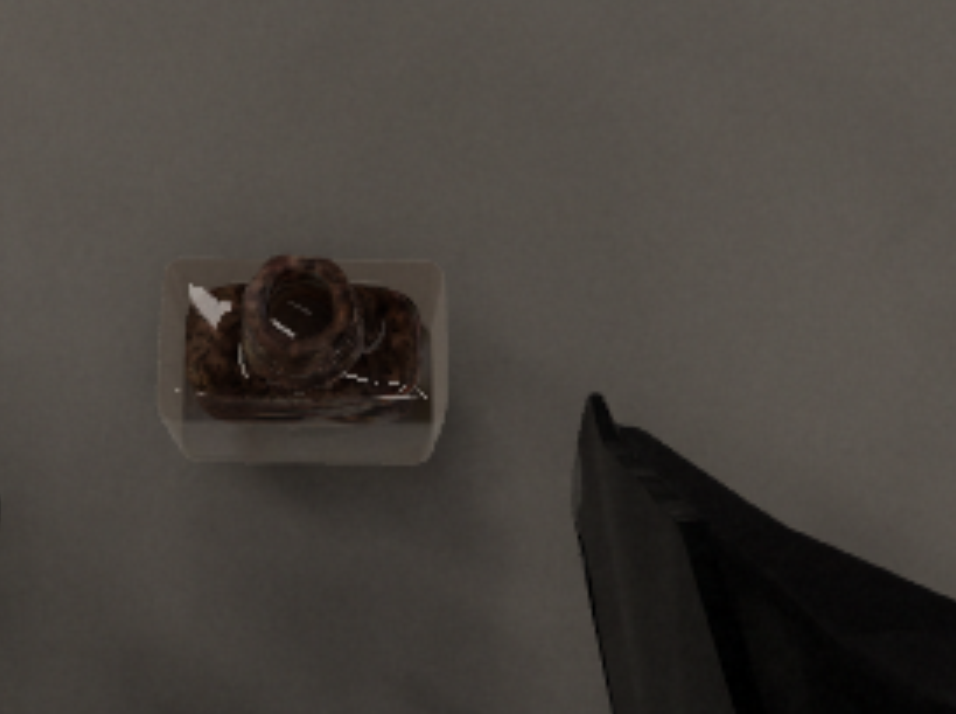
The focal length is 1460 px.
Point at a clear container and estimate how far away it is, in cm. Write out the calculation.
Pixel: (344, 334)
Edges: (158, 356), (447, 362)
Apparent span = √((447 − 158)² + (362 − 356)²) = 289 px
True span ≈ 3.4 cm
Distance from the camera = focal length × true span / apparent span = 1460 × 3.4 / 289 = 17.2 cm
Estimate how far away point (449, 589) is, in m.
0.19
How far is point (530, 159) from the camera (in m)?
0.21
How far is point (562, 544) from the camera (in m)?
0.20
